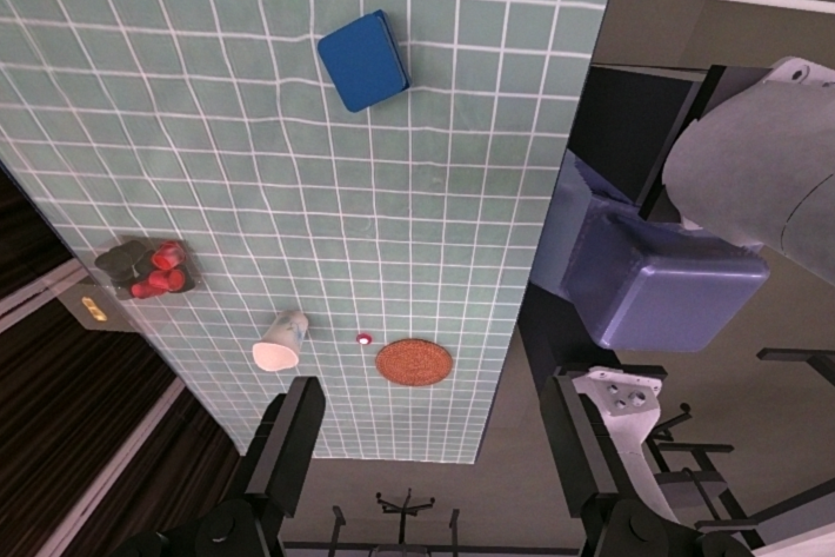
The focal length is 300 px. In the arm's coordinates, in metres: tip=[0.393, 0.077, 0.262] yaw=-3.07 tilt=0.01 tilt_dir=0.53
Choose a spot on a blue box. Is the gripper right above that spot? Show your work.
Blue box: pixel (349, 61)
Where the gripper would land: (436, 152)
Error right in the picture ≈ -0.075 m
Error up in the picture ≈ 0.093 m
Picture right, in the arm's axes = (cos(yaw), sin(yaw)) = (cos(-3.07), sin(-3.07)) = (-0.997, -0.072)
Picture up, in the arm's axes = (-sin(yaw), cos(yaw)) = (0.072, -0.997)
Move = error right * picture right + error up * picture up = -0.075 * (-0.997, -0.072) + 0.093 * (0.072, -0.997) = (0.081, -0.087) m
New position = tip + move = (0.393, 0.077) + (0.081, -0.087) = (0.474, -0.010) m
Length of the move = sqrt(0.081^2 + (-0.087)^2) = 0.119 m
Lined up (within 0.02 m)? 0.119 >= 0.02, so no
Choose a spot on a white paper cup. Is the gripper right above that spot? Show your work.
White paper cup: pixel (281, 335)
Where the gripper would land: (436, 152)
Error right in the picture ≈ -0.242 m
Error up in the picture ≈ -0.260 m
Picture right, in the arm's axes = (cos(yaw), sin(yaw)) = (cos(-3.07), sin(-3.07)) = (-0.997, -0.072)
Picture up, in the arm's axes = (-sin(yaw), cos(yaw)) = (0.072, -0.997)
Move = error right * picture right + error up * picture up = -0.242 * (-0.997, -0.072) + (-0.260) * (0.072, -0.997) = (0.223, 0.277) m
New position = tip + move = (0.393, 0.077) + (0.223, 0.277) = (0.616, 0.354) m
Length of the move = sqrt(0.223^2 + 0.277^2) = 0.356 m
Lined up (within 0.02 m)? 0.356 >= 0.02, so no
